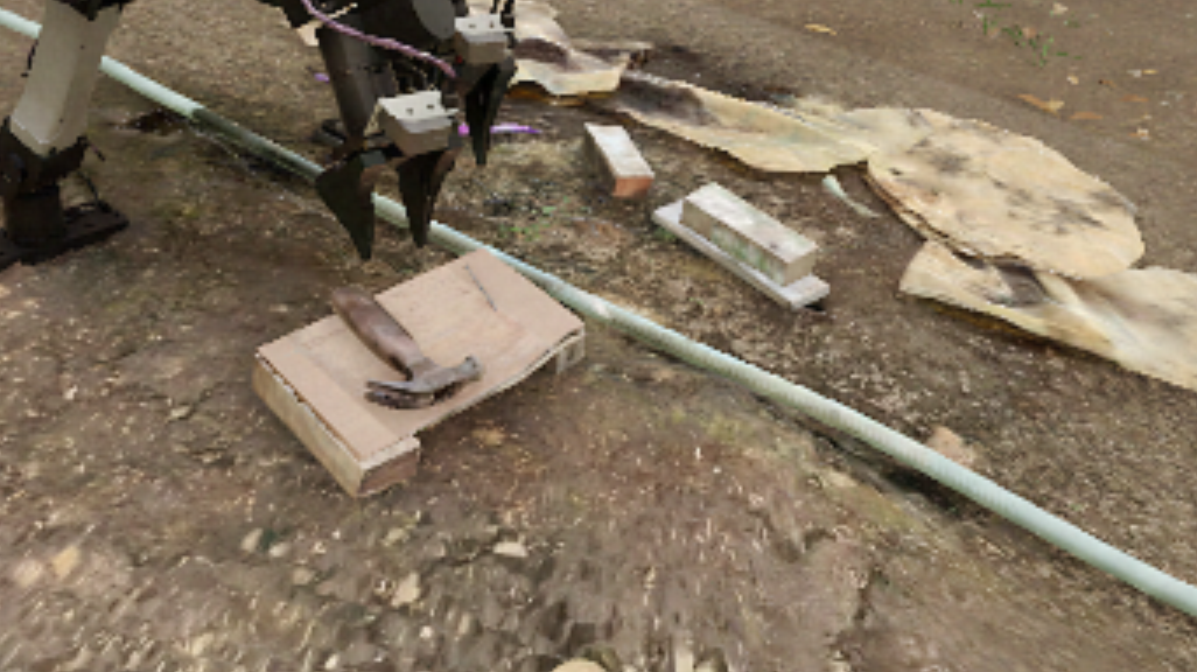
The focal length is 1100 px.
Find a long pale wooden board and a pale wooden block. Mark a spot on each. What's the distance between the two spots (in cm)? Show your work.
Long pale wooden board: pixel (796, 299), depth ≈ 140.4 cm
Pale wooden block: pixel (715, 222), depth ≈ 146.9 cm
Offset in the image plane ≈ 13.9 cm
Depth offset = 146.9 − 140.4 = 6.5 cm
Total distance = √(offset in the image plane² + depth offset²) = √(13.9² + 6.5²) = 15.3 cm
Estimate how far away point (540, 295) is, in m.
1.18
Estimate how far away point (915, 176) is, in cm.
181.6
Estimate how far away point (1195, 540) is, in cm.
111.1
